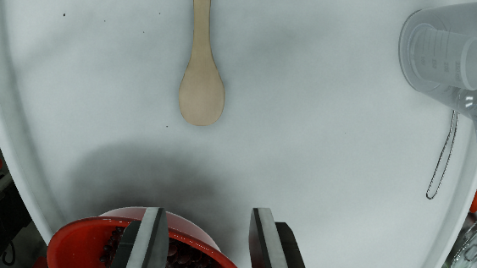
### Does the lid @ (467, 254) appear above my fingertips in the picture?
no

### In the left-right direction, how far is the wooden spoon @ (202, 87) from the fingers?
0.4 cm left

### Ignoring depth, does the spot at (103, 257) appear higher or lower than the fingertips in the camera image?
lower

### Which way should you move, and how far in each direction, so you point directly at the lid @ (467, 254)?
35.0 cm right / 15.5 cm down

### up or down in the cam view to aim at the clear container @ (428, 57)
up

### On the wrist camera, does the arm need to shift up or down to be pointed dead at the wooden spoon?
up

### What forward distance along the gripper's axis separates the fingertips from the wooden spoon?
8.1 cm

